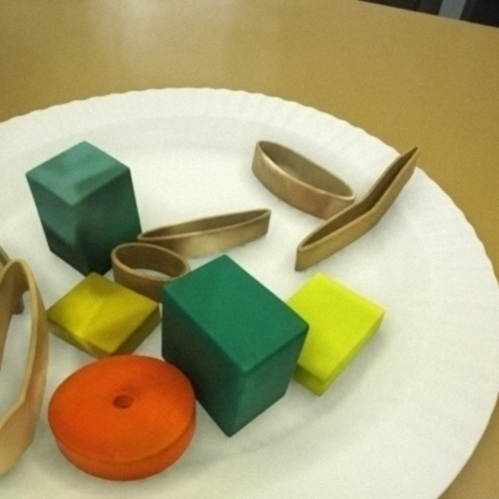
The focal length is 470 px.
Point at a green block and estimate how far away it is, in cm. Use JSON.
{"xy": [246, 366], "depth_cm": 11.1}
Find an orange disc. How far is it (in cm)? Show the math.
Position in the image: (95, 406)
Edges: (47, 418), (196, 418)
Size in pixels = 196 - 47 = 149 px
True size: about 3.6 cm
Distance = focal length * true size / size in pixels = 470 * 3.6 / 149 = 11.4 cm
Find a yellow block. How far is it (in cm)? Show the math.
Position in the image: (92, 317)
Edges: (63, 295), (144, 340)
Size in pixels = sqrt((144 - 63)^2 + (340 - 295)^2) = 93 px
True size: about 2.9 cm
Distance = focal length * true size / size in pixels = 470 * 2.9 / 93 = 14.7 cm
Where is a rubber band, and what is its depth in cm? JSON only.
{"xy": [26, 415], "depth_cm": 11.4}
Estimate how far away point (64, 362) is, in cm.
14.5
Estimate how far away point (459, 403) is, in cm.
12.8
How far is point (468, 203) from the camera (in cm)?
22.5
